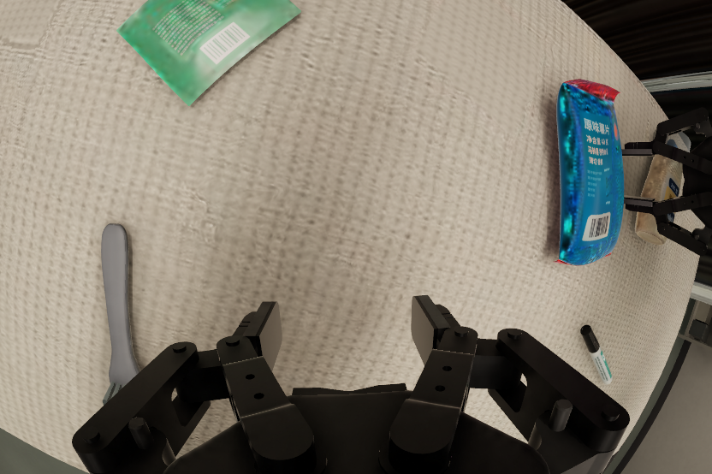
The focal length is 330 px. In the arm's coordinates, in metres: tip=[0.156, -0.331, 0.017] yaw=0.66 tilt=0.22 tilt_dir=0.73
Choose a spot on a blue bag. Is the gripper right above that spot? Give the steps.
Blue bag: pixel (598, 180)
Going straight down, the gripper lands at: (320, 274)
Gap right in the image ≈ 0.223 m
Gap up in the image ≈ 0.065 m
Image right, in the arm's axes = (cos(yaw), sin(yaw)) = (cos(0.66), sin(0.66)) = (0.790, 0.613)
Image up, in the arm's axes = (-sin(yaw), cos(yaw)) = (-0.613, 0.790)
Move = gap right · image right + gap up · image up = 0.223 · (0.790, 0.613) + 0.065 · (-0.613, 0.790) = (0.136, 0.188) m
New position = tip + move = (0.156, -0.331) + (0.136, 0.188) = (0.292, -0.143) m
Length of the move = √(0.136² + 0.188²) = 0.232 m
Lined up (within 0.02 m)? 0.232 ≥ 0.02, so no
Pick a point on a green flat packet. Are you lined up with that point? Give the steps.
Green flat packet: pixel (228, 27)
Going straight down, the gripper lands at: (320, 274)
Gap right in the image ≈ -0.055 m
Gap up in the image ≈ 0.168 m
Image right, in the arm's axes = (cos(yaw), sin(yaw)) = (cos(0.66), sin(0.66)) = (0.790, 0.613)
Image up, in the arm's axes = (-sin(yaw), cos(yaw)) = (-0.613, 0.790)
Move = gap right · image right + gap up · image up = -0.055 · (0.790, 0.613) + 0.168 · (-0.613, 0.790) = (-0.146, 0.099) m
New position = tip + move = (0.156, -0.331) + (-0.146, 0.099) = (0.010, -0.232) m
Length of the move = √((-0.146)² + 0.099²) = 0.176 m
Lined up (within 0.02 m)? 0.176 ≥ 0.02, so no
